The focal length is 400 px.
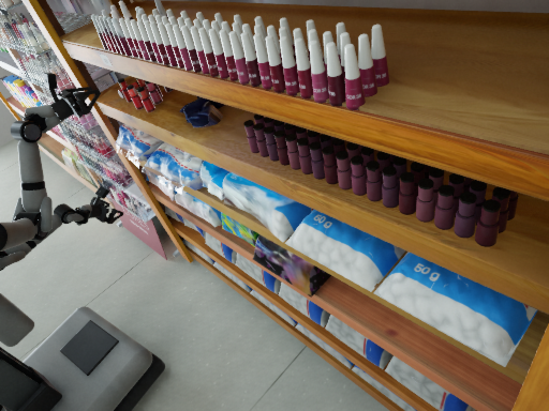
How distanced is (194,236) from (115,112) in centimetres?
62.9

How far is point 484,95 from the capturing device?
0.477 metres

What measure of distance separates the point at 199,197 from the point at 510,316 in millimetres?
889

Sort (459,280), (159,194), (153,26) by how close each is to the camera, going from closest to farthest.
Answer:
(459,280), (153,26), (159,194)

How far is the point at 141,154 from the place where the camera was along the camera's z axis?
4.349 feet

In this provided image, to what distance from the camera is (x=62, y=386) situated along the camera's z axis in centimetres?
140.6

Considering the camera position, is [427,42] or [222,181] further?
[222,181]

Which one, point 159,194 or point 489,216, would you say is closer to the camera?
point 489,216

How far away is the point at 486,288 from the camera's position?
0.693m

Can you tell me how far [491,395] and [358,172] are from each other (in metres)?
0.528

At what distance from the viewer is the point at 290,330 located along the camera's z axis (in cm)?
150.0

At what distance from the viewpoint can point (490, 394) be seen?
2.584ft

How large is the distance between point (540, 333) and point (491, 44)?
0.473 m

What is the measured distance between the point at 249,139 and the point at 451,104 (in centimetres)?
48.5

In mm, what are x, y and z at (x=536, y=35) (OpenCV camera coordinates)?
(364, -236, 549)

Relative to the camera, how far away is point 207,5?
1.104m

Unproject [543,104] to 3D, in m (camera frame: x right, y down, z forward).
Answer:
(0.297, -0.112, 0.438)

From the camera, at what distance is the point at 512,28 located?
58.2 centimetres

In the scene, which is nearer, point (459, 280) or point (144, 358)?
point (459, 280)

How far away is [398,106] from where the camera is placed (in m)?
0.506

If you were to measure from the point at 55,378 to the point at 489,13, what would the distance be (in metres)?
1.683

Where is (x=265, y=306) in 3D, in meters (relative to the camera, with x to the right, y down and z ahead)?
(-0.036, 0.403, 1.574)

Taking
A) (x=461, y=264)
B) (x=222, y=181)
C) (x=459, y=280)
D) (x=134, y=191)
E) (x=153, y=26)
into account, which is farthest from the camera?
(x=134, y=191)
